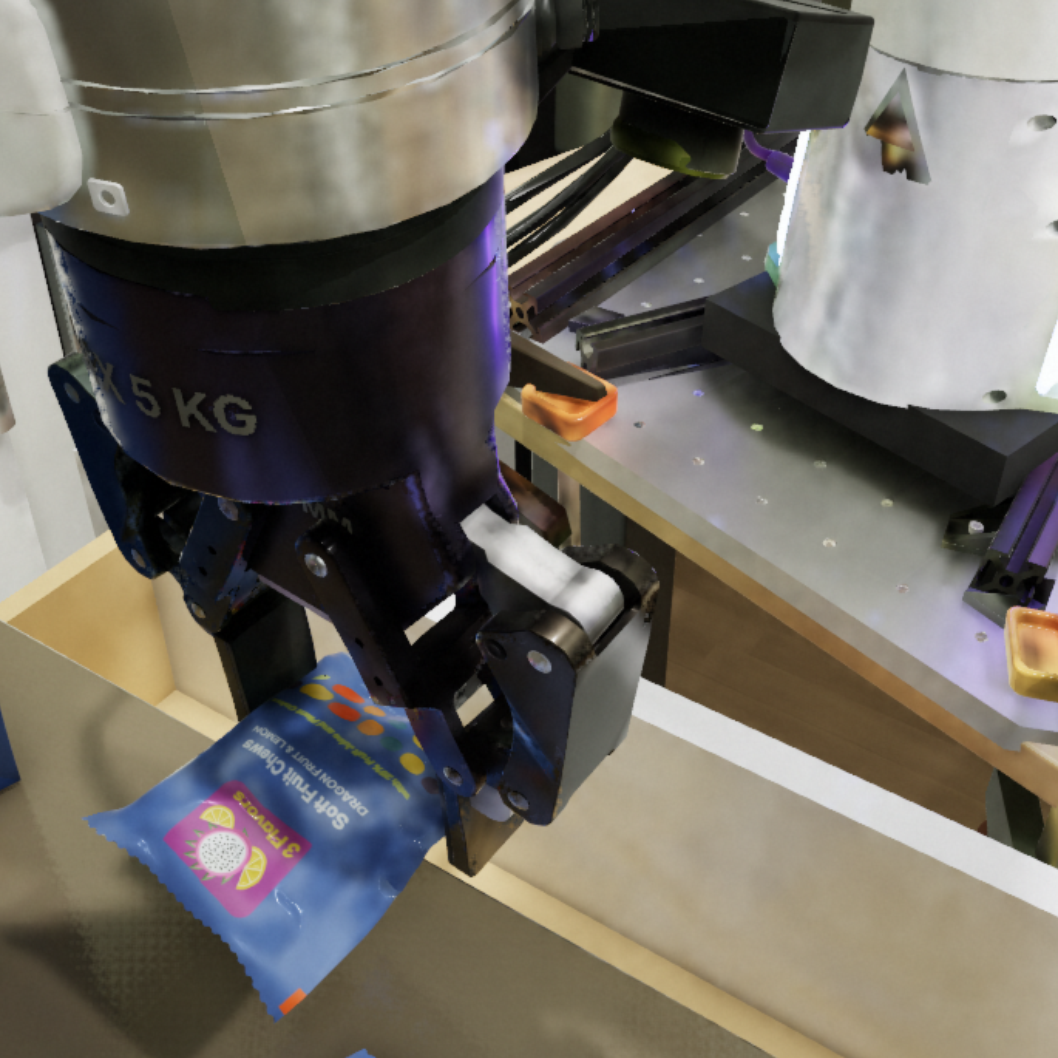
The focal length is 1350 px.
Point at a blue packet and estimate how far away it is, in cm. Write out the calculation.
Position in the image: (260, 830)
Opposite edges: (219, 739), (383, 914)
Size in pixels = √((383 - 219)² + (914 - 739)²) = 240 px
Physical size ≈ 5.9 cm
Depth = focal length · physical size / size in pixels = 1350 · 5.9 / 240 = 33.2 cm
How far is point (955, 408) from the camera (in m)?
0.581
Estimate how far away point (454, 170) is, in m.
0.190
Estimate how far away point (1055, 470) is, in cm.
59.6
